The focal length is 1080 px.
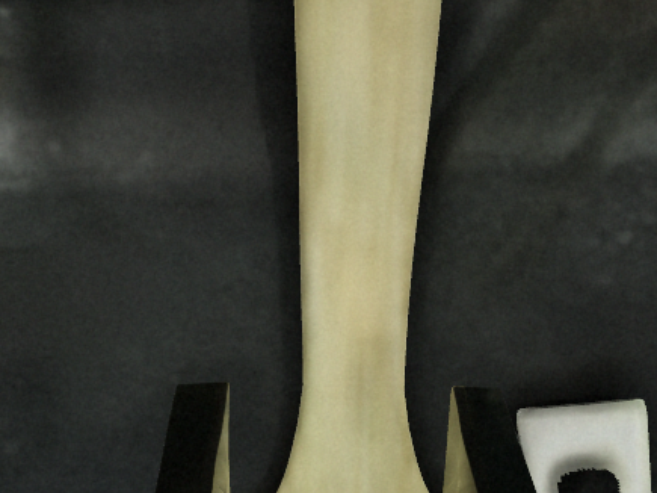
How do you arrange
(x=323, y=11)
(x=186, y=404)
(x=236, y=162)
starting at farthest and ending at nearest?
(x=236, y=162) > (x=323, y=11) > (x=186, y=404)

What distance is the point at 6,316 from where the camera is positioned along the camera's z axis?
0.20 meters

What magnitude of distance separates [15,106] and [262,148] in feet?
0.14

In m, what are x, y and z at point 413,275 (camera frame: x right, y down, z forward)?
(0.015, 0.005, 0.199)

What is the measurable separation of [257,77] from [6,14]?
4.3 centimetres

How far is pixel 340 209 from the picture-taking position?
18.4cm

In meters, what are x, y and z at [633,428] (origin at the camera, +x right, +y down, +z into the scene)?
(0.057, 0.034, 0.203)

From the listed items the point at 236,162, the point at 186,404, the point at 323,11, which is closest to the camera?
the point at 186,404

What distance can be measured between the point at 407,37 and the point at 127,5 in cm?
4.7

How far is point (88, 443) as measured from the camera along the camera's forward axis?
0.21m

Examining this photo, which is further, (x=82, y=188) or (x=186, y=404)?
(x=82, y=188)

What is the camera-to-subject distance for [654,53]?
185 millimetres

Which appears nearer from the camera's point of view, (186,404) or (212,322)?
(186,404)

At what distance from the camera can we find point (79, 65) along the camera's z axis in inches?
7.23

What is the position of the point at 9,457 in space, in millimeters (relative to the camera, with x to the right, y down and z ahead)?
(-64, 43, 215)

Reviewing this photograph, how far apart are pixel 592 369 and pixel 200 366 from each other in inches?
2.96

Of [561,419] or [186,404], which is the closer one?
[186,404]

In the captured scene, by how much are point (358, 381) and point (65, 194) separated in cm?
6.3

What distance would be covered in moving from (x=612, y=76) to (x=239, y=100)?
6.3 centimetres

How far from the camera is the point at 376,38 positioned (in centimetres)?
17.0

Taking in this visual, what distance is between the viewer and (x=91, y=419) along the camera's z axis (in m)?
0.21

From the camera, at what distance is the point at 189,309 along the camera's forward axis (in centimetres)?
20.1

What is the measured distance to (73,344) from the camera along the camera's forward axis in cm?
20.4
